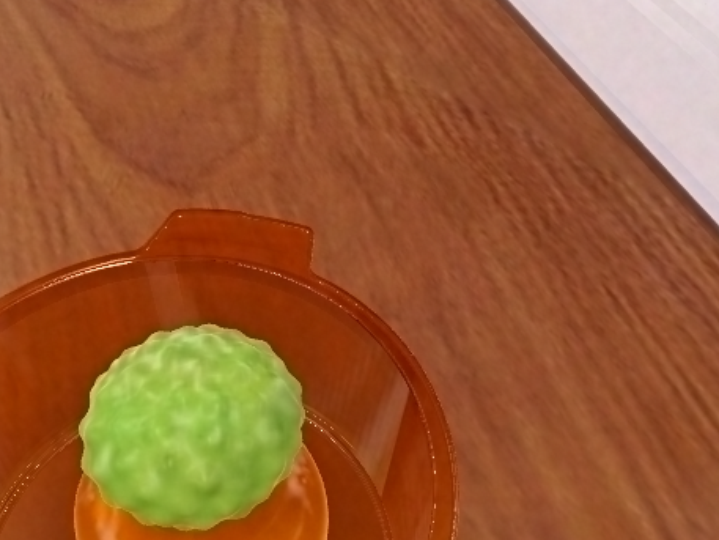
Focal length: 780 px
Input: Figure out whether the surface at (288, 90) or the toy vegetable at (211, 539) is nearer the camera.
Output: The toy vegetable at (211, 539)
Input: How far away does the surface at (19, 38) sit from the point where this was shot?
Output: 245 millimeters
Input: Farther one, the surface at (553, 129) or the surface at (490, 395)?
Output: The surface at (553, 129)
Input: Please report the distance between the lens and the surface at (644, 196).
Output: 199 millimeters
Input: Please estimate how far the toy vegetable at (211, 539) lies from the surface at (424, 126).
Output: 139 millimeters
